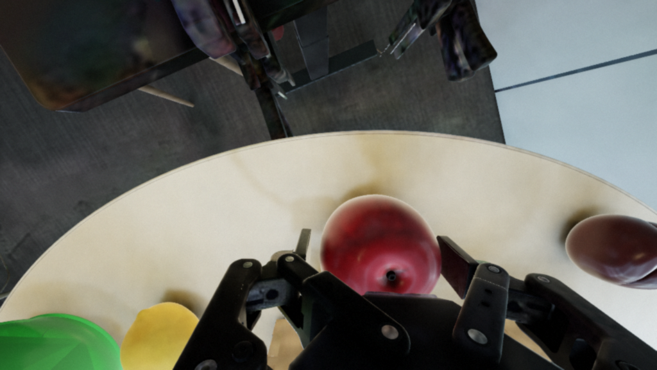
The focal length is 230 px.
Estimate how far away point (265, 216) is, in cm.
19.1
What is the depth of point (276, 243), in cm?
19.6
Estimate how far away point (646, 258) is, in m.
0.14
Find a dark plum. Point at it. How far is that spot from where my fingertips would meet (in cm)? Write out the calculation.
Where the fingertips would meet: pixel (369, 236), depth ~ 16.9 cm
Dark plum: pixel (605, 248), depth ~ 15.8 cm
Ahead = object depth - fingertip depth = 15.8 - 16.9 = -1.1 cm
Right of the fingertips ~ 16.4 cm
Down from the fingertips ~ 0.6 cm
Distance = sqrt(ahead**2 + right**2 + down**2) = sqrt((-1.1)**2 + 16.4**2 + 0.6**2) = 16.4 cm
